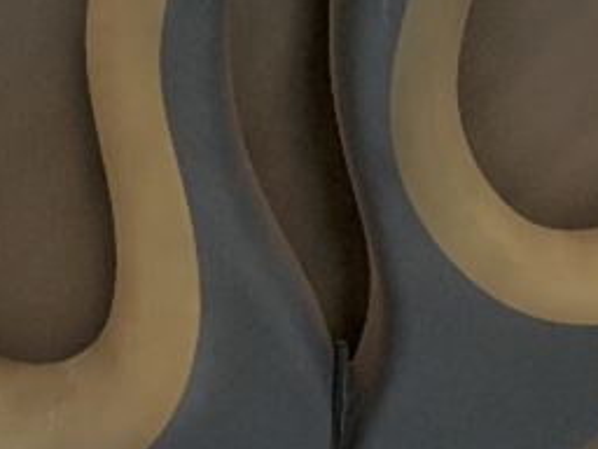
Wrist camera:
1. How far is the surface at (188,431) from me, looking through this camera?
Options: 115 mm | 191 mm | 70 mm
70 mm
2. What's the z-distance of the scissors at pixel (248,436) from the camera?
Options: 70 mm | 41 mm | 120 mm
70 mm
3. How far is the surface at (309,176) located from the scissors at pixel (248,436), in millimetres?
21 mm
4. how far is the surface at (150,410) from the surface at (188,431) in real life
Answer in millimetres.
3 mm
